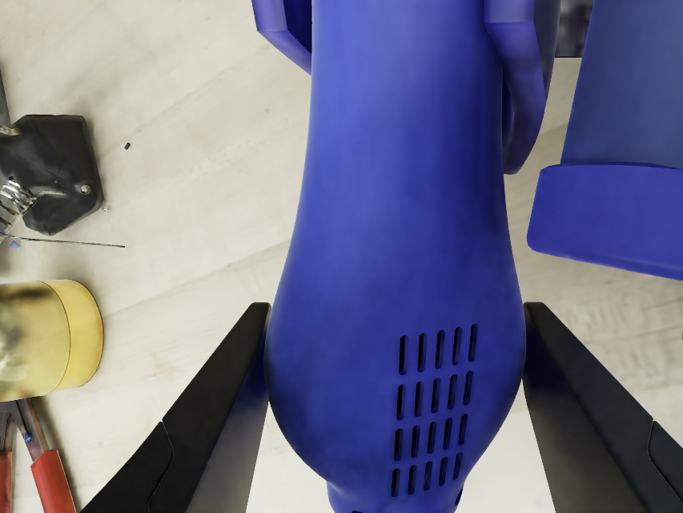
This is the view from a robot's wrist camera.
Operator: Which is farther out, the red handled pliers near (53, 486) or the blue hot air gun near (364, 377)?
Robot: The red handled pliers
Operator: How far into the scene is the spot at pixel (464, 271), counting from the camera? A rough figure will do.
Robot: 9 cm
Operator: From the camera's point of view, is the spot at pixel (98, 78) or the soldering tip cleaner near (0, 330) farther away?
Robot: The spot at pixel (98, 78)
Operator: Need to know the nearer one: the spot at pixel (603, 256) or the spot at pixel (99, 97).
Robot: The spot at pixel (603, 256)
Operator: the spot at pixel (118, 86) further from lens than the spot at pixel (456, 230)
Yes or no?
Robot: Yes
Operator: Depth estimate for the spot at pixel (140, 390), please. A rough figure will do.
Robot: 29 cm
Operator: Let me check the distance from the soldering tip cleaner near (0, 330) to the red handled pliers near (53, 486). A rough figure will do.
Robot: 11 cm
